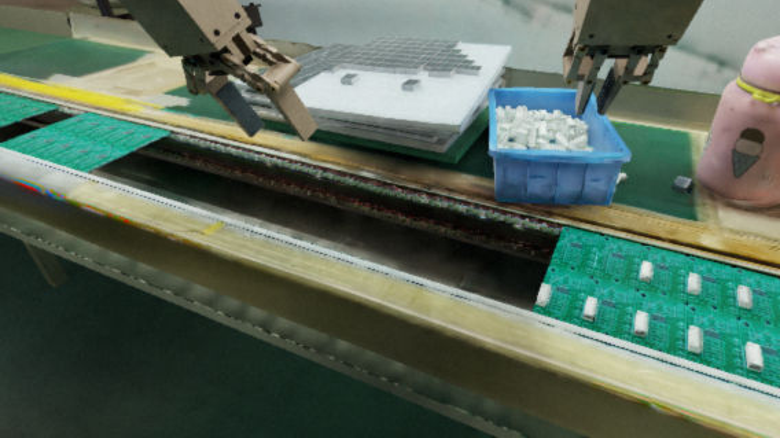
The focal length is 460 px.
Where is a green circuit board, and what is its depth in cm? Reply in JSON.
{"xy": [723, 339], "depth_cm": 33.9}
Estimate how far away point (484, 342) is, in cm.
33.0
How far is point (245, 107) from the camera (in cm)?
45.5
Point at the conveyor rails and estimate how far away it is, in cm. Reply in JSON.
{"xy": [635, 398], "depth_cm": 29.3}
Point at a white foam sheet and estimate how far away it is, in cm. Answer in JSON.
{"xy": [381, 105], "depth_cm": 50.5}
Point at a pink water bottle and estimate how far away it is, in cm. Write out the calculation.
Pixel: (772, 164)
Endpoints: (740, 204), (777, 101)
Size in the image = √((777 - 740)² + (204 - 101)²) = 109 px
Physical size ≈ 10.6 cm
Depth = focal length × physical size / size in the image = 460 × 10.6 / 109 = 44.7 cm
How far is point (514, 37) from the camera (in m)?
2.075
